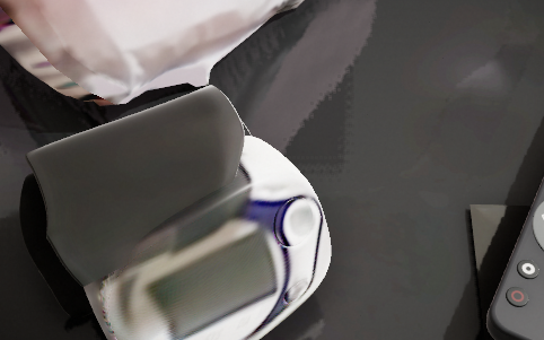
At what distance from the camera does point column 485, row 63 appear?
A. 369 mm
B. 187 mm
A. 369 mm
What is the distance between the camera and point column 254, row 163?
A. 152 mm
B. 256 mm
B. 256 mm
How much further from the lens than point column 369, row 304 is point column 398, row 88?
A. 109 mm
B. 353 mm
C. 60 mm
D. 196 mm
C. 60 mm
